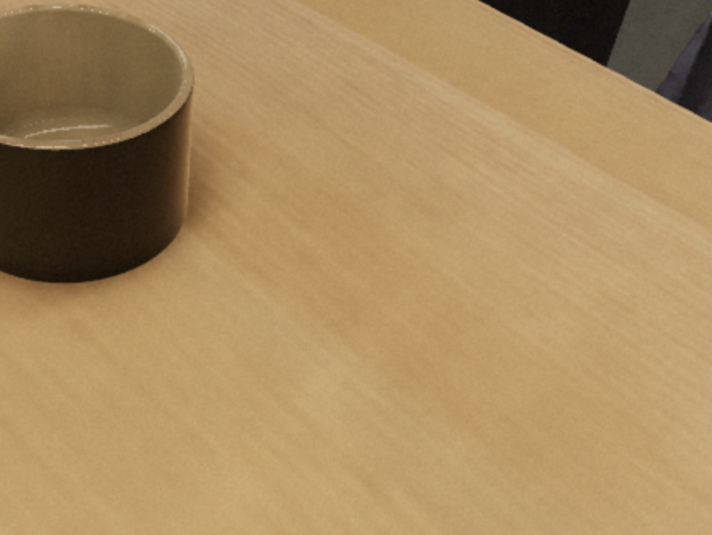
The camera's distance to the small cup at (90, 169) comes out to 200 millimetres.
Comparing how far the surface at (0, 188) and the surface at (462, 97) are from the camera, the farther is the surface at (462, 97).
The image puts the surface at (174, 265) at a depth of 230 millimetres.
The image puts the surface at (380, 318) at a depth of 227 millimetres.
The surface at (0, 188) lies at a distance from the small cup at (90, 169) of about 19 millimetres.
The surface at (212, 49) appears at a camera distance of 299 millimetres.
